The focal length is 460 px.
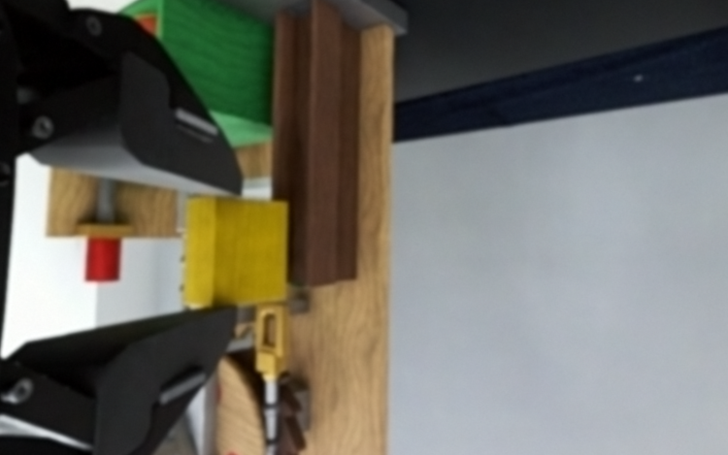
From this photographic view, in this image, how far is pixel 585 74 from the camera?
34.5cm

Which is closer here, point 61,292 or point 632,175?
point 632,175

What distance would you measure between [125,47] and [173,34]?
11.7 centimetres

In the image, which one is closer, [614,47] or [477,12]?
[477,12]

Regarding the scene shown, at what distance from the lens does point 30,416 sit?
96 mm

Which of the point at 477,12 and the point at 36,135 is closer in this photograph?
the point at 36,135

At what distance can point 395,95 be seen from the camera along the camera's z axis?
42.0 cm

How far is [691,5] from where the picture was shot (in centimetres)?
23.2

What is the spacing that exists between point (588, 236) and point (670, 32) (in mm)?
315

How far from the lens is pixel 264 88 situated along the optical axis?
0.26 metres

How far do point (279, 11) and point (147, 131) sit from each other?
14.8 cm

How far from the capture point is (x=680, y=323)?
469 mm

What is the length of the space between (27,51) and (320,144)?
0.13m

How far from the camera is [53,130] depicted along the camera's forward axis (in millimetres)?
98

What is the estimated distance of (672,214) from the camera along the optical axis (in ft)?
1.56

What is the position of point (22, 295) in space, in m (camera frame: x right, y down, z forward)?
(-1.043, 0.202, 1.593)

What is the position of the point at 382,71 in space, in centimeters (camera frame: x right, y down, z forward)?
(1.3, -8.7, 24.9)

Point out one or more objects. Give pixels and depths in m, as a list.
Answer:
- weight [239,238]: 0.198 m
- rod [97,269]: 0.288 m
- chain [272,357]: 0.218 m
